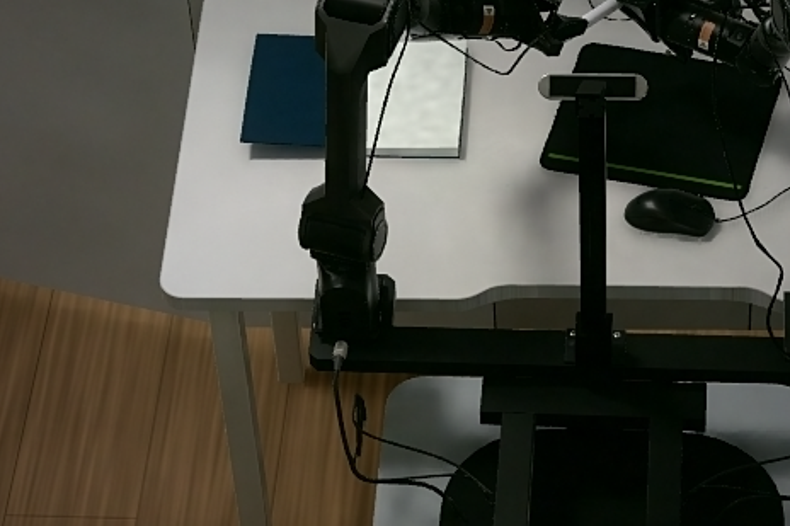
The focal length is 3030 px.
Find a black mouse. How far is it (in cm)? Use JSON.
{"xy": [661, 205], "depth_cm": 386.5}
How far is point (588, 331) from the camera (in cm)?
363.5
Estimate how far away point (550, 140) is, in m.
4.004
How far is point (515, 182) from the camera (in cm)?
395.6
